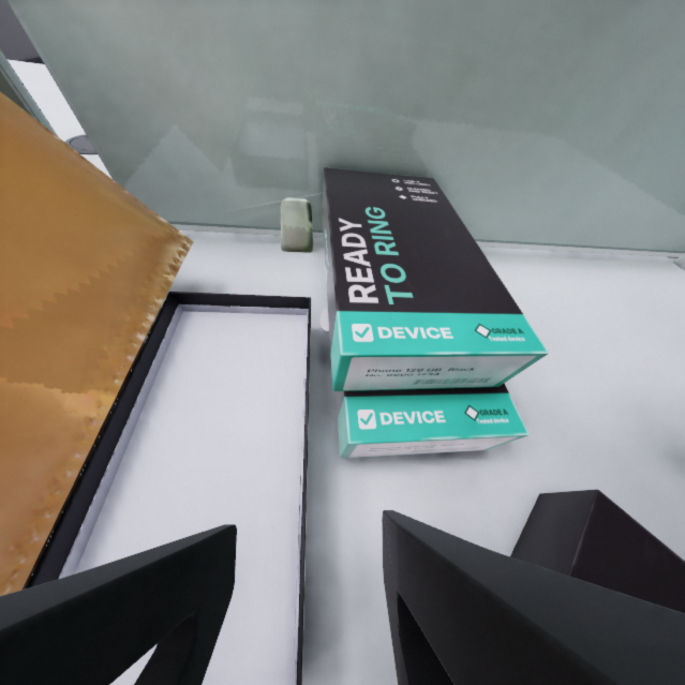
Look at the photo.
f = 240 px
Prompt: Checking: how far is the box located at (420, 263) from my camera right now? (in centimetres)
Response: Approximately 15.2 centimeters.

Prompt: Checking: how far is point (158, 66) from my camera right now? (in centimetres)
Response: Approximately 16.7 centimeters.

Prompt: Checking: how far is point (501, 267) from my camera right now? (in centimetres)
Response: Approximately 30.3 centimeters.

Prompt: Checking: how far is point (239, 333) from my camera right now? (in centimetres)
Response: Approximately 17.9 centimeters.

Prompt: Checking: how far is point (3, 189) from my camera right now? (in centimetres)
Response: Approximately 11.6 centimeters.

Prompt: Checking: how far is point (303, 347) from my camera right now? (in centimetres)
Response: Approximately 17.9 centimeters.

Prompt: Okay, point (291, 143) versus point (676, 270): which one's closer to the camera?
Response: Point (291, 143).

